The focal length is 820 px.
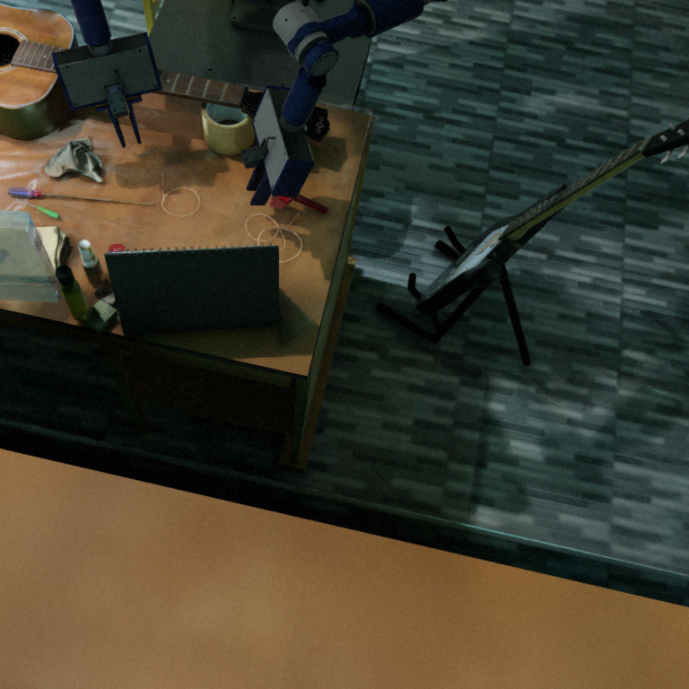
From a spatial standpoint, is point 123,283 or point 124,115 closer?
point 123,283

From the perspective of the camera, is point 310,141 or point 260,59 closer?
point 310,141

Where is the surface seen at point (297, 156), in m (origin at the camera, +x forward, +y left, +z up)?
(1.247, 0.071, 0.285)

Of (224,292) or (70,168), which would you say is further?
(70,168)

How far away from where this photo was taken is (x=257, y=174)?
4.549ft

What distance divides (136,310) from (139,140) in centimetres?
33.9

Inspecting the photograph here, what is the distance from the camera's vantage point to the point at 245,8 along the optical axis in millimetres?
2020

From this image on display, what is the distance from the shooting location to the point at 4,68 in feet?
4.757

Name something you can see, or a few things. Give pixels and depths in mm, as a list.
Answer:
- long purple handled screwdriver (10, 190): 1434 mm
- green bottle (74, 293): 1272 mm
- black floor stand (463, 309): 1961 mm
- small green box (96, 318): 1337 mm
- desk calendar (248, 288): 1292 mm
- grey crumpled cloth (67, 159): 1453 mm

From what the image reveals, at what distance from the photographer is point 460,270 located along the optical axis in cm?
184.4

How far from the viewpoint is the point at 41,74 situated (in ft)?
4.760

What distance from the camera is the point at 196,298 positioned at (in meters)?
1.295

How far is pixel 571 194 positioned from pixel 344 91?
2.248 ft

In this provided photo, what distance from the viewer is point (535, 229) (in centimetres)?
174.5

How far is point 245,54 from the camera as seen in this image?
197.4 centimetres

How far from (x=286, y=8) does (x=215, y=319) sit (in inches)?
19.23

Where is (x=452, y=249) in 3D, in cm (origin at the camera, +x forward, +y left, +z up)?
(218.7, -28.8, 25.2)

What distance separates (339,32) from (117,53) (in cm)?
36.9
